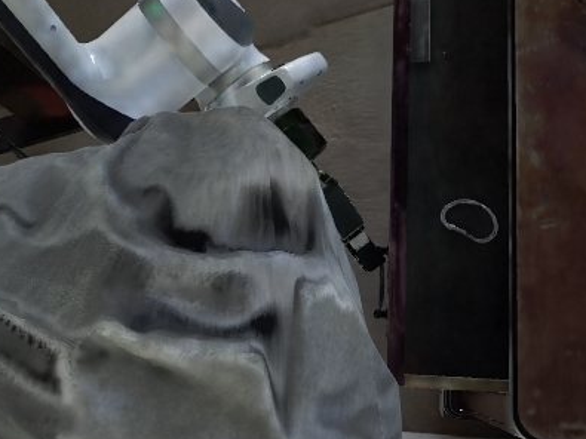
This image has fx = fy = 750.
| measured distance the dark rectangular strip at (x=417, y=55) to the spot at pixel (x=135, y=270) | 54 cm. |
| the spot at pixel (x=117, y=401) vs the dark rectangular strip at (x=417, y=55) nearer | The spot at pixel (x=117, y=401). |
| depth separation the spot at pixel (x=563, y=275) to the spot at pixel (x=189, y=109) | 92 cm. |
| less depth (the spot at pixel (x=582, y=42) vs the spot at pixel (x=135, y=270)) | The spot at pixel (x=135, y=270). |
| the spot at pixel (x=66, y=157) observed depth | 44 cm. |
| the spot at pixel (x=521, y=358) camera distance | 64 cm. |
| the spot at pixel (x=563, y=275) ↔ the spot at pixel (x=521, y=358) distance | 8 cm. |
